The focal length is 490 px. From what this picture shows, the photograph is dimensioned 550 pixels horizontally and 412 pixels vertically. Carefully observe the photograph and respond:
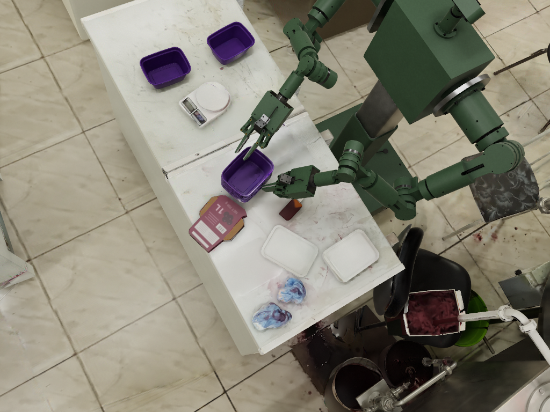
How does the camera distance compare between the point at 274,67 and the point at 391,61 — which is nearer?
the point at 391,61

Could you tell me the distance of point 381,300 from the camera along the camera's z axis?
201.5cm

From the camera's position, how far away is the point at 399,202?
1.55m

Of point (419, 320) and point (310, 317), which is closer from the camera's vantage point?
point (310, 317)

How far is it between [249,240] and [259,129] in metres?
0.42

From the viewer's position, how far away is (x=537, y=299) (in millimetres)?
2103

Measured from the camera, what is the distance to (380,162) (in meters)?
2.56

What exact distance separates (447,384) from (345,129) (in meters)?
1.17

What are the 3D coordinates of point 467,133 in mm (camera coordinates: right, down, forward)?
(583, -220, 1492)

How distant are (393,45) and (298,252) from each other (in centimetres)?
75.3

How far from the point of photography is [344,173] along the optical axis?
4.604 ft

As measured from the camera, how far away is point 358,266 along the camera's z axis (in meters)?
1.74

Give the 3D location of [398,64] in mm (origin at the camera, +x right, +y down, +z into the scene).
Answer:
(396, -453, 1577)

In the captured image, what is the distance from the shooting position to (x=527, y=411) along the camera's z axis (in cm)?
156.4

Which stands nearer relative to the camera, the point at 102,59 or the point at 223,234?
the point at 223,234

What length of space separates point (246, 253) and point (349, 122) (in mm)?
733

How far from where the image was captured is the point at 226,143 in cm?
181.9
